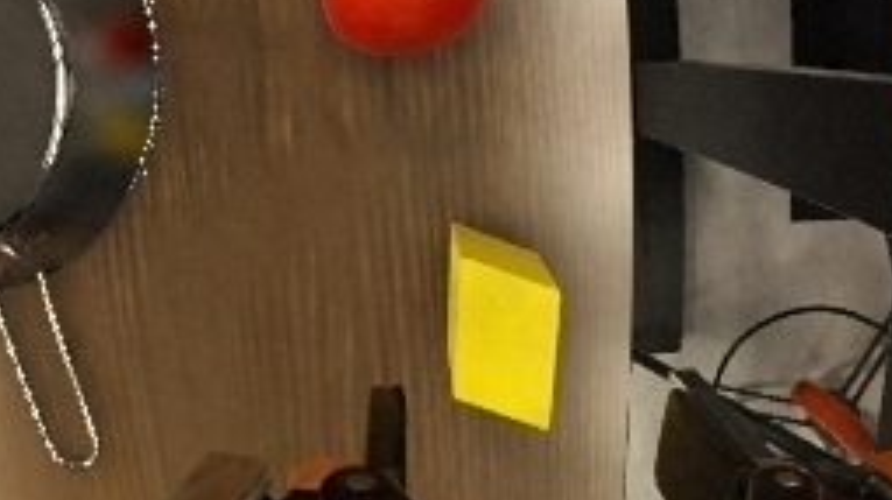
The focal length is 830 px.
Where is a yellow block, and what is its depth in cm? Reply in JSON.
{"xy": [491, 312], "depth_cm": 21.1}
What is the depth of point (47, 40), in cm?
21.0
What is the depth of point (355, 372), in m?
0.26
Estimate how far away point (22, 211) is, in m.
0.23
